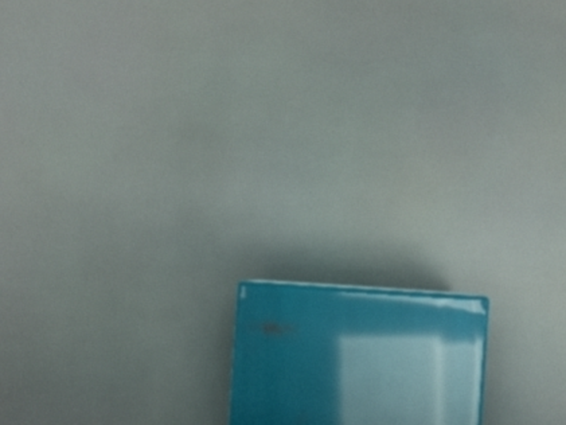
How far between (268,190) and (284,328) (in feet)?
0.15

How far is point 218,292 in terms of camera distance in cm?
17.8

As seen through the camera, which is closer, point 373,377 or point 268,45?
point 373,377

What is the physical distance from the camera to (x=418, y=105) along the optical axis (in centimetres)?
17.9

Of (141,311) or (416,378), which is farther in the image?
(141,311)

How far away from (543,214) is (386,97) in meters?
0.04

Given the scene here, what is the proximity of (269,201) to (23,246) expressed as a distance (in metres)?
0.05

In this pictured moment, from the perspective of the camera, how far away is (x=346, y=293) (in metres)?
0.14

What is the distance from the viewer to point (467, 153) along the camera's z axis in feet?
0.58

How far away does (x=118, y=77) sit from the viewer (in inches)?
7.16

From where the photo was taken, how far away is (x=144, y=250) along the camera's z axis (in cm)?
17.9

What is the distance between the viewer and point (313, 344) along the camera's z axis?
0.450ft

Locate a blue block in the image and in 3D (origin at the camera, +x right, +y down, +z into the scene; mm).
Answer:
[402,390], at (18, 28, 136)

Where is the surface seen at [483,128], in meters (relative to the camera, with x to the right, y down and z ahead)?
(0.040, -0.017, 0.178)

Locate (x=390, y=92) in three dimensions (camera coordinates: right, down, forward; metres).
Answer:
(0.021, -0.024, 0.179)

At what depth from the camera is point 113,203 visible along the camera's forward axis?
0.591 ft
